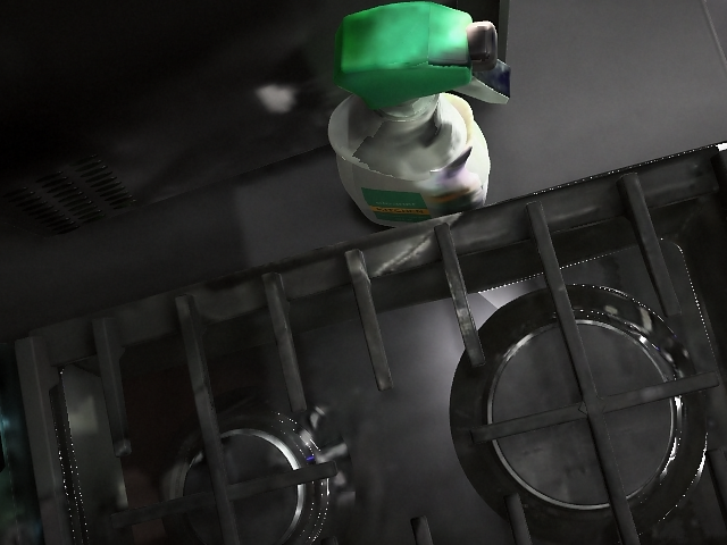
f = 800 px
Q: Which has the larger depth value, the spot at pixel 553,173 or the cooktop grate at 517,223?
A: spot at pixel 553,173
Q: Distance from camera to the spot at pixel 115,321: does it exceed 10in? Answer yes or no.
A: yes
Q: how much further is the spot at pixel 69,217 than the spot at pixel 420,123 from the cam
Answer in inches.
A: 7.4
